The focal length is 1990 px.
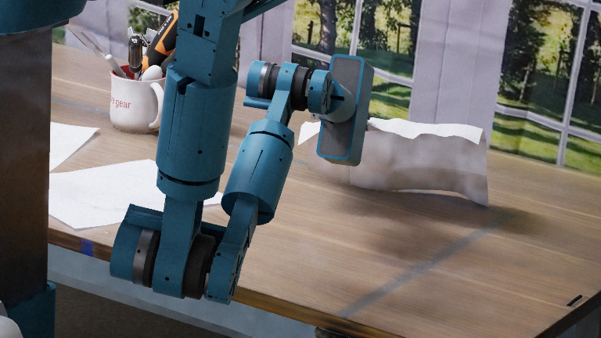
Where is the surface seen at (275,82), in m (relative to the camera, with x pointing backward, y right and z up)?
(-2.538, -0.032, 0.110)

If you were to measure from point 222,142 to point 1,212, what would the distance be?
1.228ft

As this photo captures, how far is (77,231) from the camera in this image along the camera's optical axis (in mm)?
2756

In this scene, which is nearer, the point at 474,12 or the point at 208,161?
the point at 208,161

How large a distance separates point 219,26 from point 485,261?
0.69 m

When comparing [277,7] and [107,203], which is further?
[277,7]

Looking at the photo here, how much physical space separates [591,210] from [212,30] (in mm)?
938

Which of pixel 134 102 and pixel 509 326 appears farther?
pixel 134 102

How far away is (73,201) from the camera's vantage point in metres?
2.86

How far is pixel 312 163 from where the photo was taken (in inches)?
118.87

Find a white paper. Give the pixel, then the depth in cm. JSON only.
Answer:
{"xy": [389, 143], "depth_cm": 294.0}

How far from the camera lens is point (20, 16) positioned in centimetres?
239.0

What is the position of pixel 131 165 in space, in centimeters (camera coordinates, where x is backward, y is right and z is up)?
(-302.5, -25.6, 0.5)

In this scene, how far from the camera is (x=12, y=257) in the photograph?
2557 millimetres

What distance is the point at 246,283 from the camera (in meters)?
2.61

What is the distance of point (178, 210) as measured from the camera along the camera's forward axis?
2338mm

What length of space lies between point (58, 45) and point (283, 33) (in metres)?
0.49

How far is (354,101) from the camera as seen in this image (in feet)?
8.72
